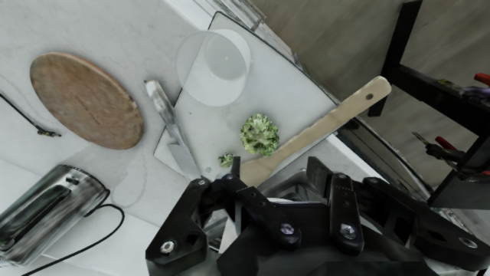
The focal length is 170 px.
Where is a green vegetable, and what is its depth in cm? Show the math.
Location: (256, 125)
Edge pixels: (251, 153), (268, 118)
Size in the image = sqrt((268 - 251)**2 + (153 - 118)**2) = 39 px
Actual size ~ 5.5 cm
Distance = focal length * actual size / size in the image = 170 * 5.5 / 39 = 24.0 cm
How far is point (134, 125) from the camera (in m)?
0.30
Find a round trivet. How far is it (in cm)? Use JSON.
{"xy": [99, 106], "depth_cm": 28.2}
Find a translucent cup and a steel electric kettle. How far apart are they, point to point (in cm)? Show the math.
Translucent cup: pixel (209, 54), depth ~ 20.4 cm
Steel electric kettle: pixel (60, 202), depth ~ 37.9 cm
Difference across the image ~ 44.9 cm
Depth difference = 37.9 - 20.4 = 17.5 cm
Distance = sqrt(difference across the image**2 + depth difference**2) = sqrt(44.9**2 + 17.5**2) = 48.2 cm
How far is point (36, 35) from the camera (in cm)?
23.3
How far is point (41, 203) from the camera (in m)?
0.33
